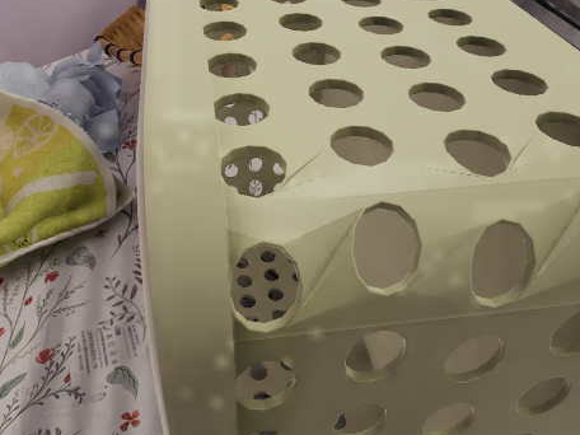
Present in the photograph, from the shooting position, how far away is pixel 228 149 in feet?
0.26

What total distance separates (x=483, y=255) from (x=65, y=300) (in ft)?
0.98

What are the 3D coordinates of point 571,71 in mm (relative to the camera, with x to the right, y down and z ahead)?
(46, -23, 107)

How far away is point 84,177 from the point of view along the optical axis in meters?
0.42

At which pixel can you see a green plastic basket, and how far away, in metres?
(481,209), 0.077 metres

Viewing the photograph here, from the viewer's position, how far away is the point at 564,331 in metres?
0.13

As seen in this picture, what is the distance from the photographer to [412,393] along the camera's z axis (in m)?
0.09

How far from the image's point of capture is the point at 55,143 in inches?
16.42

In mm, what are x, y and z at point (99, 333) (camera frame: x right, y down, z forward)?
(-118, 73, 342)

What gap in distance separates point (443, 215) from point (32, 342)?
1.118ft

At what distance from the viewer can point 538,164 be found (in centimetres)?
8.2

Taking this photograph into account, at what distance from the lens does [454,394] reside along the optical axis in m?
0.09

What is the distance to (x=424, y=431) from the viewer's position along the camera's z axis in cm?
9.6

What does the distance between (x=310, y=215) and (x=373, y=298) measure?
0.01 metres
